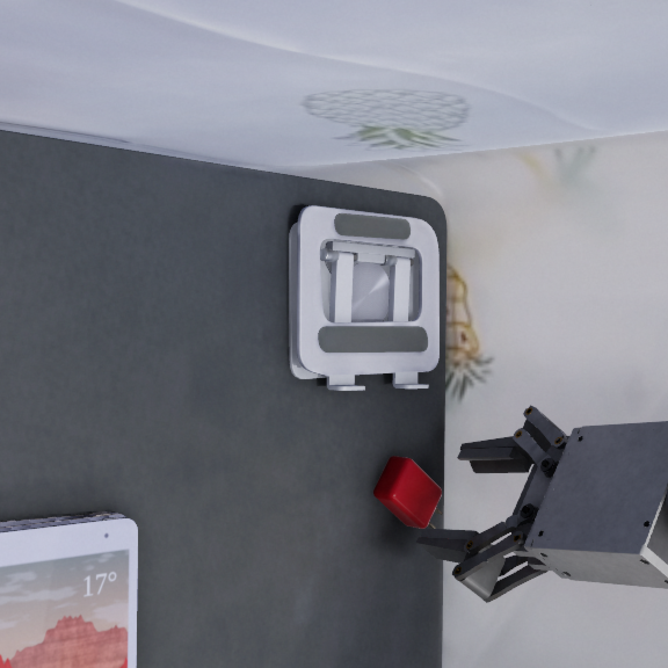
Looking at the picture, what's the actual width of the red plug charger in centimetres? Round it. Return JSON.

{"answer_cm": 5}

